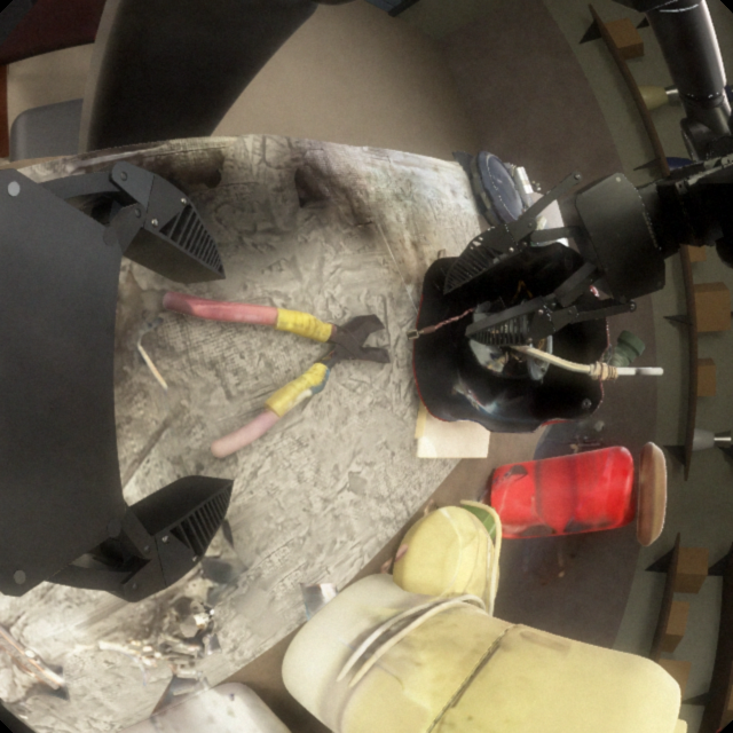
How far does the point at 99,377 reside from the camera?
0.065 meters

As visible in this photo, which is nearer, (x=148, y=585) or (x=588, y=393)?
(x=148, y=585)

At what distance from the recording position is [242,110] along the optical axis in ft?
3.197

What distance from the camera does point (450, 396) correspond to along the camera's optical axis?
390mm

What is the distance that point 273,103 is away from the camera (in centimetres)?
106.2

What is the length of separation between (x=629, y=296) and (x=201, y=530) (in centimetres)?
26.9

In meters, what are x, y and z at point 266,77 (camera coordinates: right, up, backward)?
(-0.402, 1.160, -1.032)

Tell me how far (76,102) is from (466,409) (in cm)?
98.7

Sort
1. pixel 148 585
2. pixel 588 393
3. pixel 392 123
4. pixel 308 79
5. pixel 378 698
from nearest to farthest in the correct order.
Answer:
pixel 148 585, pixel 378 698, pixel 588 393, pixel 308 79, pixel 392 123

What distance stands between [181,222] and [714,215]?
258 mm

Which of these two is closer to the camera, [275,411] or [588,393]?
[275,411]

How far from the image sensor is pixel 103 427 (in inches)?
2.58

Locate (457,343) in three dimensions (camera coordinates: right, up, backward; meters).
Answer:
(0.115, 0.030, -0.431)

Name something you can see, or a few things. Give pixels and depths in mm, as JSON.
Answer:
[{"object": "red cylindrical container", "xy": [585, 488], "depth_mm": 392}, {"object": "dark blue round disc", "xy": [494, 186], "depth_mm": 498}, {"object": "pliers", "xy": [306, 326], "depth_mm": 271}]

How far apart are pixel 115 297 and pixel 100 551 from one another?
8.7cm

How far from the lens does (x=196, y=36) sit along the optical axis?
176mm

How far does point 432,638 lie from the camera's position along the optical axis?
0.731 ft

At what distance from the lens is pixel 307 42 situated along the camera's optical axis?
1.166m
